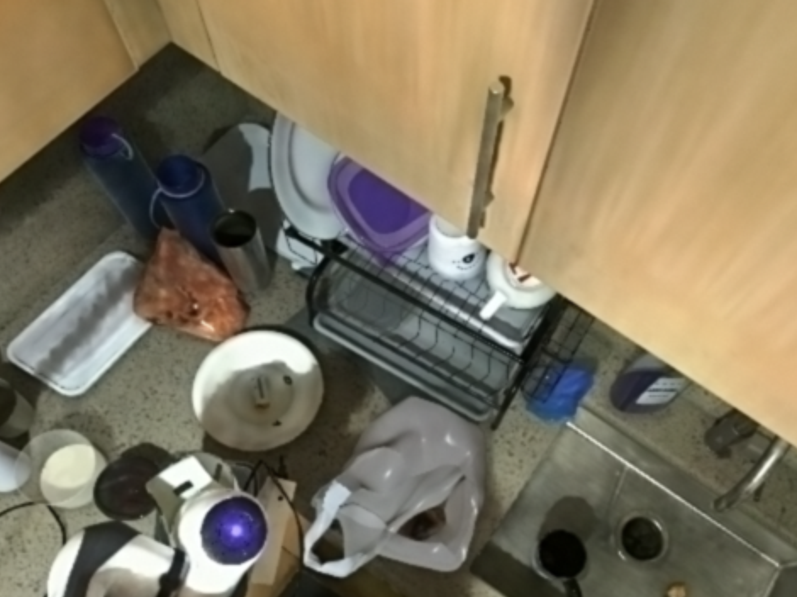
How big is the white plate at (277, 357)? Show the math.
Physical span ≈ 23.1 cm
Edges: (192, 390), (323, 390)
Span in the image = 323 − 192 = 131 px
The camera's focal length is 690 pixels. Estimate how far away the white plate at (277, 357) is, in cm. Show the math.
Distance = focal length × physical span ÷ span in the image = 690 × 23.1 ÷ 131 = 121.7 cm
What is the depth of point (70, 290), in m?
1.30
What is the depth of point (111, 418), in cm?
123.7
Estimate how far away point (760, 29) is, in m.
0.39
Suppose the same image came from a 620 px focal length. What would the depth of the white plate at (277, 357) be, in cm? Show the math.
Distance = focal length × physical span ÷ span in the image = 620 × 23.1 ÷ 131 = 109.3 cm
